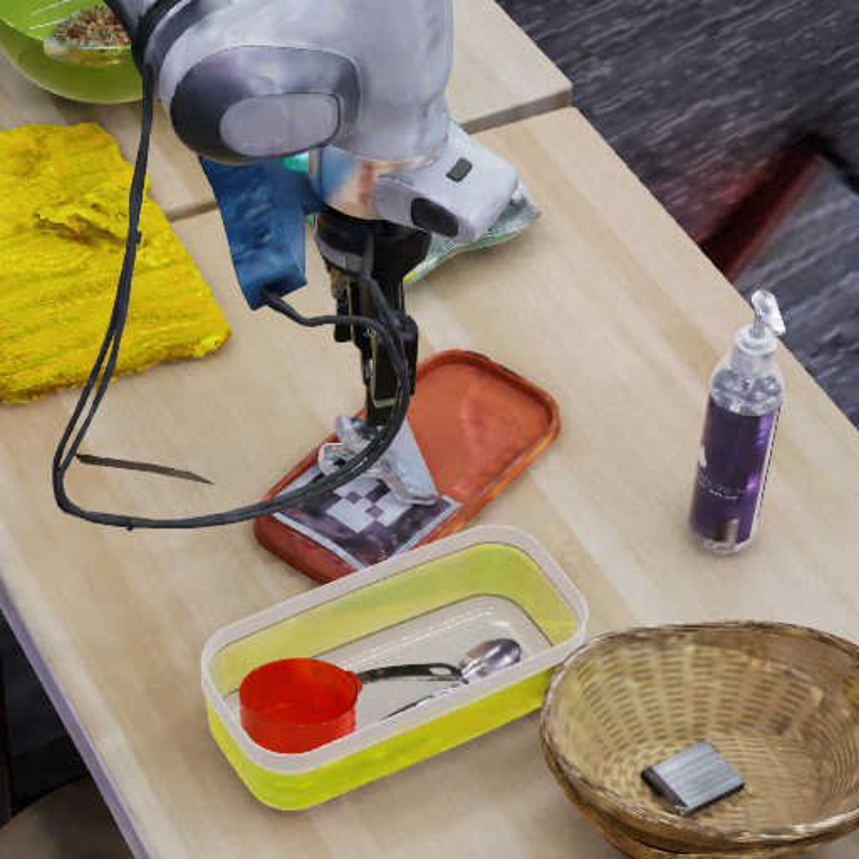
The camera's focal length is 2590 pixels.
the purple pump bottle at <757, 410> grasp width: 0.05 metres
depth reading for the small square block: 1.58 metres
